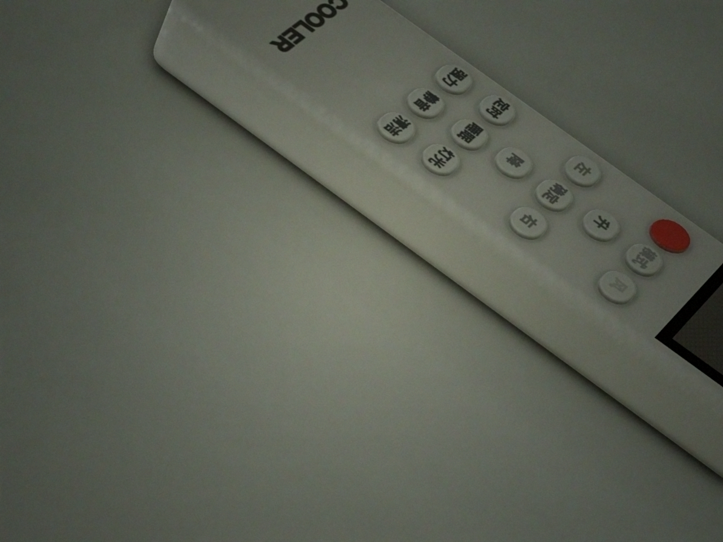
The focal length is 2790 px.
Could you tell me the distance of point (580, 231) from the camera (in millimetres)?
575

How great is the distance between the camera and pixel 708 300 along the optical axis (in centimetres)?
57.3

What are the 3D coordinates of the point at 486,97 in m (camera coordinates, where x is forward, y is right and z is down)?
(0.592, 0.027, -0.037)

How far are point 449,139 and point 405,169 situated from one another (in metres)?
0.016

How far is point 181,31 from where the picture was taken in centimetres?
58.3

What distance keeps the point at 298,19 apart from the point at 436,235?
0.058 metres

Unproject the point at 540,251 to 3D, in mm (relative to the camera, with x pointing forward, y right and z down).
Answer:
(566, 36, -4)

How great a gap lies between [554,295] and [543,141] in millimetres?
42

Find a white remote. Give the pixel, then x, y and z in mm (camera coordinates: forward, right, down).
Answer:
(541, 214), at (573, 37, -12)

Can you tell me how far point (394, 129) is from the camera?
575 millimetres

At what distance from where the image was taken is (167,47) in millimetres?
587

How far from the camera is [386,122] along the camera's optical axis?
1.889 feet

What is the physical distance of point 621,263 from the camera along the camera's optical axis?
1.877ft

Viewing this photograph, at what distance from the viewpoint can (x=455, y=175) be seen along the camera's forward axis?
1.881ft

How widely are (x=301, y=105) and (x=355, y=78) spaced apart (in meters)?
0.016
